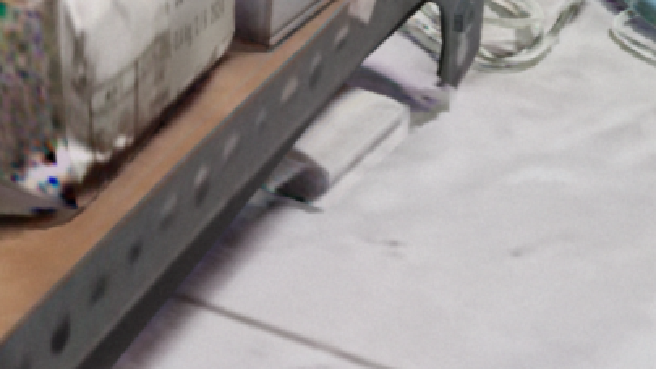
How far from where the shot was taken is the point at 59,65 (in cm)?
50.5

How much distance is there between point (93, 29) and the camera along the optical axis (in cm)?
52.3

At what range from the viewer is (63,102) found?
0.514 metres

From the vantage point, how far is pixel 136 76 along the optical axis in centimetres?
55.9

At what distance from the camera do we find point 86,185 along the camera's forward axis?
543 mm

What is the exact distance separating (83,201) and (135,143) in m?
0.033

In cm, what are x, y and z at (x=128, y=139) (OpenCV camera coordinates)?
(-5.8, -1.3, 56.4)

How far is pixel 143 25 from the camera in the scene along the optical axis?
55.4cm

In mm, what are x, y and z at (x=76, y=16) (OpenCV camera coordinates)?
(-67, -44, 509)

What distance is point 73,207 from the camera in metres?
0.541

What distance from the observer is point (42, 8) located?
1.616 feet

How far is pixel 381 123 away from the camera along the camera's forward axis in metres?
0.708

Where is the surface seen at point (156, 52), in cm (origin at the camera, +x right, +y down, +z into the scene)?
(-5.1, -3.9, 56.7)
